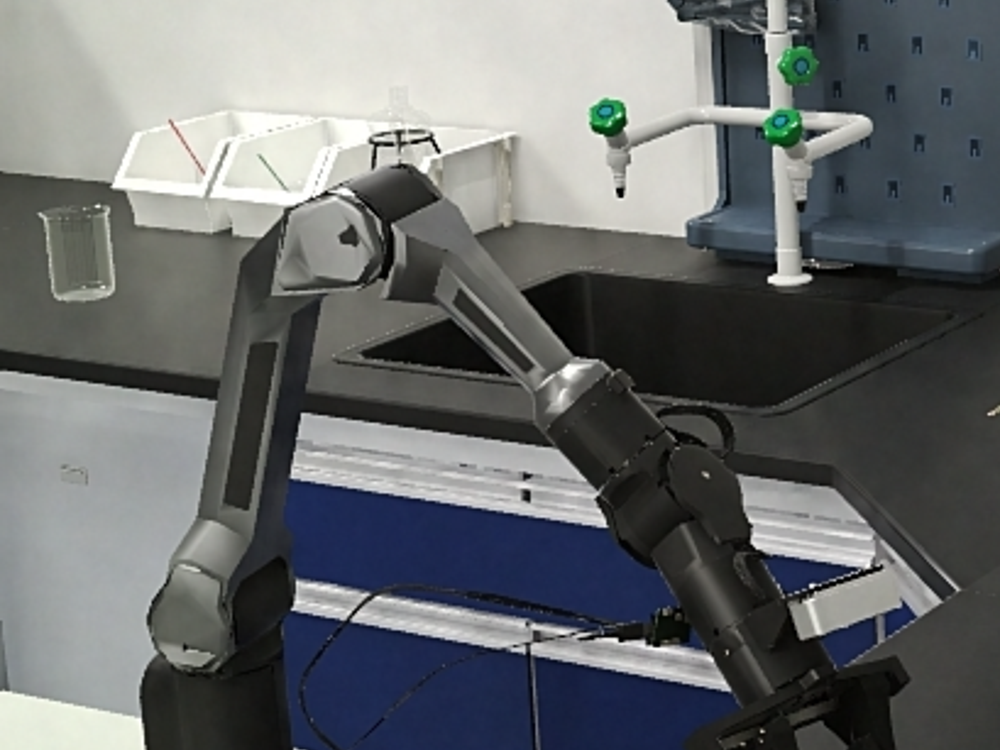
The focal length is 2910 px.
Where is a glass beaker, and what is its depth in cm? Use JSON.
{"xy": [69, 282], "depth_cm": 325.7}
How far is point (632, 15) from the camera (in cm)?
344.1
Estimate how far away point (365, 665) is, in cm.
297.5
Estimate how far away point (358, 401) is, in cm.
284.1
